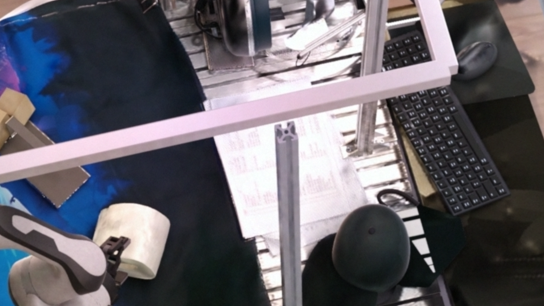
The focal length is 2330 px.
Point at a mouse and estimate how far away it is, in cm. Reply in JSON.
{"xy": [479, 55], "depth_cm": 452.4}
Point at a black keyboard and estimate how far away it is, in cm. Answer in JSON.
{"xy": [458, 154], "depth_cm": 446.9}
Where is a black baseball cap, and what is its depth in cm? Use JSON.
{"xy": [333, 289], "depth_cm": 432.7}
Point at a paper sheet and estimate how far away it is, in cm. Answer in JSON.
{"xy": [353, 192], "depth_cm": 443.3}
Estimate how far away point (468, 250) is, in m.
4.399
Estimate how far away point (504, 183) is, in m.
4.447
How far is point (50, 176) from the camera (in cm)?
446.3
